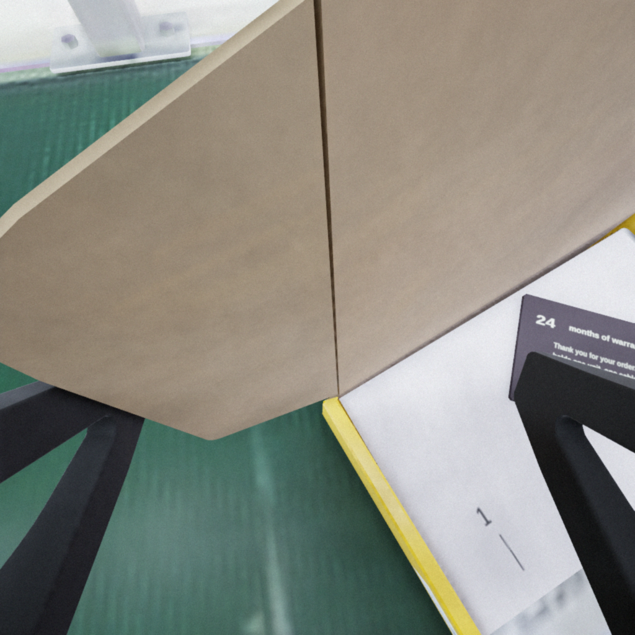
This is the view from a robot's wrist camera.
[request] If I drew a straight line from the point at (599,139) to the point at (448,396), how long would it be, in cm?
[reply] 10.7 centimeters.
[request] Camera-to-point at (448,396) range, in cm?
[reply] 15.8 centimeters.
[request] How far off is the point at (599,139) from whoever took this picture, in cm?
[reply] 8.3 centimeters.
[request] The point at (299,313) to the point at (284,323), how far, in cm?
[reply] 0.4 centimeters.
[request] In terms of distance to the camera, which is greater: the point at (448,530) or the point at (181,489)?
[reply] The point at (181,489).
